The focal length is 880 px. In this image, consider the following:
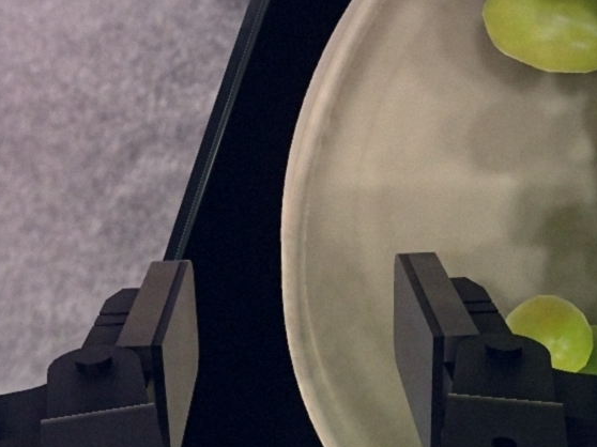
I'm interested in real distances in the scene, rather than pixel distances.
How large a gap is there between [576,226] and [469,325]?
126 millimetres

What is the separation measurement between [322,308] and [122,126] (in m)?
0.385

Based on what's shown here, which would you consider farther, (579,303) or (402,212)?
(579,303)

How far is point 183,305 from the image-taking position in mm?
145

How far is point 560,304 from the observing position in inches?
7.74

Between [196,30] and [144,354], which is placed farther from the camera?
[196,30]

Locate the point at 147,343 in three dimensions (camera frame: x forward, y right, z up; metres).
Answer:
(0.123, -0.021, -0.017)

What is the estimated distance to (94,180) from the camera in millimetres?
575

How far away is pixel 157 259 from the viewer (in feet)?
1.985

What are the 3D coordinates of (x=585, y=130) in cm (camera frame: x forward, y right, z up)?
(23.3, 7.6, 2.4)

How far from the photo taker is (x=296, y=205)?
0.174m

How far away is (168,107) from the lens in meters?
0.578

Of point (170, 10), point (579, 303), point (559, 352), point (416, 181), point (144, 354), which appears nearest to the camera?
point (144, 354)

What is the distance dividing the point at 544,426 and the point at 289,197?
0.306ft

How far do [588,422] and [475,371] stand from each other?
15mm

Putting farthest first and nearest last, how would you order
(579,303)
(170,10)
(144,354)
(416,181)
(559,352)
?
(170,10) → (579,303) → (416,181) → (559,352) → (144,354)

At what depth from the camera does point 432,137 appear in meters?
0.218

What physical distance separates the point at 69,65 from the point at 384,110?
383 millimetres

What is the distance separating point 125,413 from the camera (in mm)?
94

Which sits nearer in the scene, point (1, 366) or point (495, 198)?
point (495, 198)

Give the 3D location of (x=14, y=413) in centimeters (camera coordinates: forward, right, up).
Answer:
(11.4, -3.7, -2.5)

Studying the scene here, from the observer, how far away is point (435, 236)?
8.89 inches

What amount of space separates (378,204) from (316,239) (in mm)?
19
